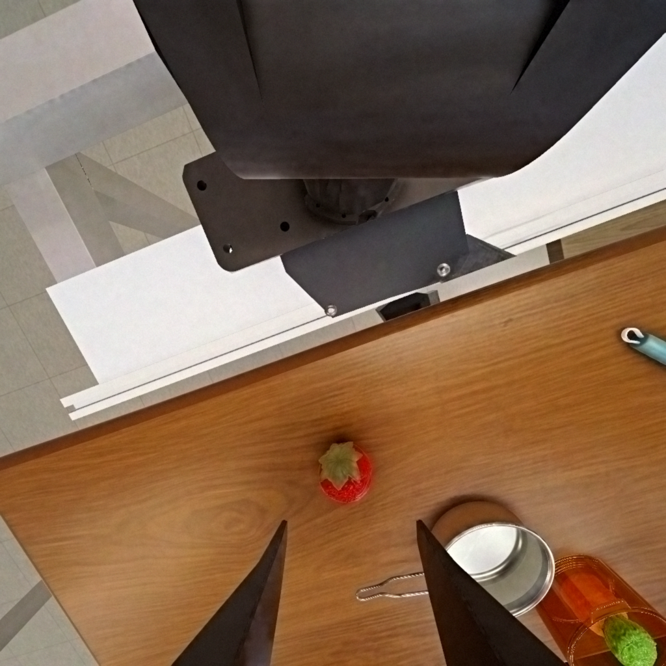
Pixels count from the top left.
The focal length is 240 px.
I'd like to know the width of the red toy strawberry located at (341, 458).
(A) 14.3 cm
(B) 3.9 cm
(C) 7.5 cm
(B) 3.9 cm
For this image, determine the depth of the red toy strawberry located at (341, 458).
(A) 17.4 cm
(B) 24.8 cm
(A) 17.4 cm
